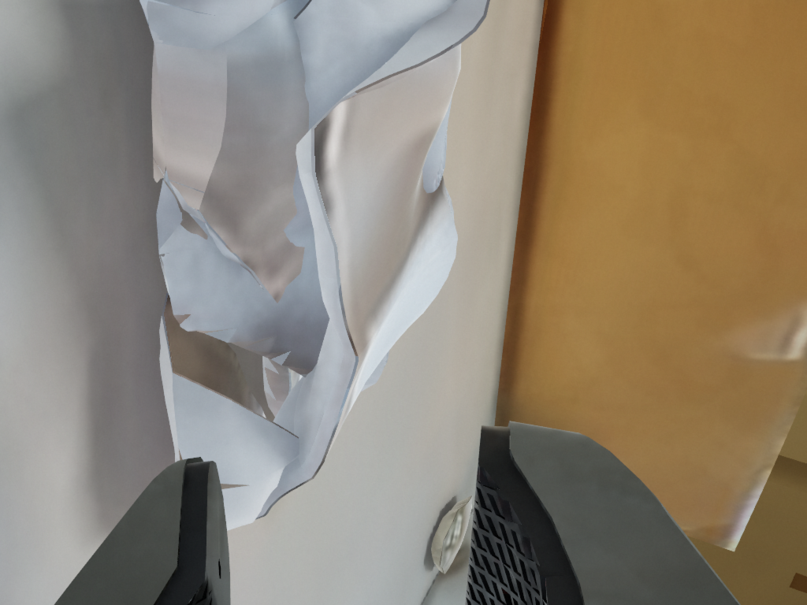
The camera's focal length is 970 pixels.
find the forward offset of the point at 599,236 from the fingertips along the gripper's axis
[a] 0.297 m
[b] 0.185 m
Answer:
[b]
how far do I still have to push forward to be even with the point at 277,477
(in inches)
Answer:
0.6 in
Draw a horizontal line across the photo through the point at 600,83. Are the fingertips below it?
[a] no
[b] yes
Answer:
[b]
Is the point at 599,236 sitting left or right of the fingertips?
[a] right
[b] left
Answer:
[a]
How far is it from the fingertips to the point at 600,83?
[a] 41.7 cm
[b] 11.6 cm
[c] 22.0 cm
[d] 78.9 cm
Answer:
[c]
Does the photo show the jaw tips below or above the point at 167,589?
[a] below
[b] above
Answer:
[b]
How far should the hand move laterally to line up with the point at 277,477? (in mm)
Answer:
12 mm to the left
